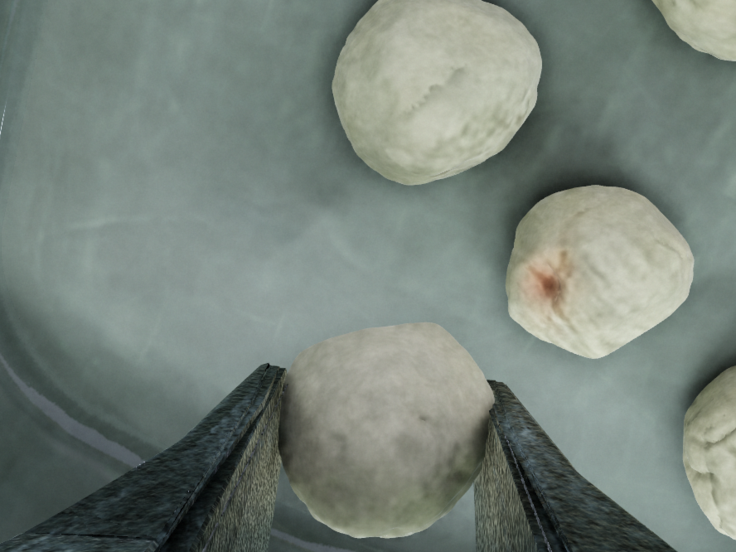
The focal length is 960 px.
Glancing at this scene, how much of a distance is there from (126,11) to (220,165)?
0.106 feet

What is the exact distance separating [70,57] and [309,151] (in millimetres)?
47

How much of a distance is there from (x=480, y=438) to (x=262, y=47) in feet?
0.276

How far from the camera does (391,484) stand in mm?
125

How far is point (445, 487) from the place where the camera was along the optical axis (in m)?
0.128

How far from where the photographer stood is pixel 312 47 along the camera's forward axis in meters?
0.173

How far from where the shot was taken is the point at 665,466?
0.199m

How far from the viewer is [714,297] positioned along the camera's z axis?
7.34 inches

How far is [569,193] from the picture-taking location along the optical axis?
6.60 inches

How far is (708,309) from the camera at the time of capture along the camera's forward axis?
18.7 centimetres

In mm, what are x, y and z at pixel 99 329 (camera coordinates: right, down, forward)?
(-54, 11, 193)

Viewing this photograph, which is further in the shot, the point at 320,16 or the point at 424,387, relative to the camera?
the point at 320,16

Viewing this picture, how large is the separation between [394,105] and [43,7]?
70mm

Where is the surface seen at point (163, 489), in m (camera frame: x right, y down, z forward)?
(-0.021, 0.021, 0.096)

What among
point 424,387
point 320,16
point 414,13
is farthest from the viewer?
point 320,16

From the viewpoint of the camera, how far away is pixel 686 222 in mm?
182

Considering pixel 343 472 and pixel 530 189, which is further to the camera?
pixel 530 189

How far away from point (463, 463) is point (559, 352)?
0.068m

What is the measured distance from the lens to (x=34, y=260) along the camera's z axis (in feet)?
0.619

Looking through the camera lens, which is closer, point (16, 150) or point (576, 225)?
point (576, 225)

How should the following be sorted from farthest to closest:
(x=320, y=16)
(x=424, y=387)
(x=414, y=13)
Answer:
(x=320, y=16) → (x=414, y=13) → (x=424, y=387)

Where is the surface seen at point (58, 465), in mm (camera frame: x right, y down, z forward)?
(-62, 38, 191)

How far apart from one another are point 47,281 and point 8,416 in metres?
0.028
